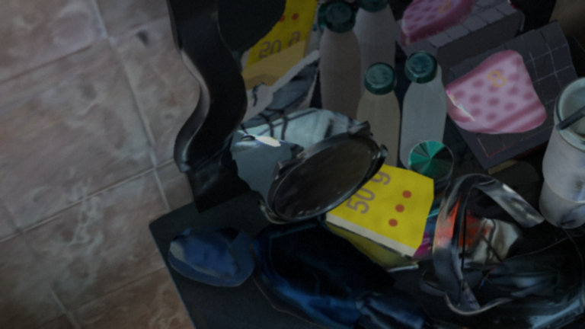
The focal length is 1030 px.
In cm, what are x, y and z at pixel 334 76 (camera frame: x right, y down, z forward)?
(5.7, -12.1, 141.7)

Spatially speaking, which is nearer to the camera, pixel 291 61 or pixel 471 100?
pixel 291 61

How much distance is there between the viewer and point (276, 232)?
1.42 meters

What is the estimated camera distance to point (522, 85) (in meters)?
1.48

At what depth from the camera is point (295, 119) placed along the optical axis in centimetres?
143.4

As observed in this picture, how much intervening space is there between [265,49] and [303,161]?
0.16 m

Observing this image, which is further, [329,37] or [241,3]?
[329,37]

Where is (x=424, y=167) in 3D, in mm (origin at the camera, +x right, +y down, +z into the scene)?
(181, 5, 1420)

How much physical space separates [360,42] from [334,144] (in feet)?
0.64

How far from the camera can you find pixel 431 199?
55.05 inches

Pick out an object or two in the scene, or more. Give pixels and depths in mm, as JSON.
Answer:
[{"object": "pink packet", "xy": [516, 105], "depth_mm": 1485}, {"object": "round mirror", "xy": [322, 192], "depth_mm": 1335}]

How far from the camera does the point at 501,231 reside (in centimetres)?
143.4

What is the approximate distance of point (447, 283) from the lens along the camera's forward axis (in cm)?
139.1

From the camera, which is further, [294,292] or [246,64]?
[294,292]

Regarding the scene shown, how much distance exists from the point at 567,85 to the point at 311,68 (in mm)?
331

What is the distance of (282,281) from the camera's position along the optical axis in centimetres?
140.0

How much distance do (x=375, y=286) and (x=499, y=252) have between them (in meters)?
0.18

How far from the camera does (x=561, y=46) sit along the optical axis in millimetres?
1531
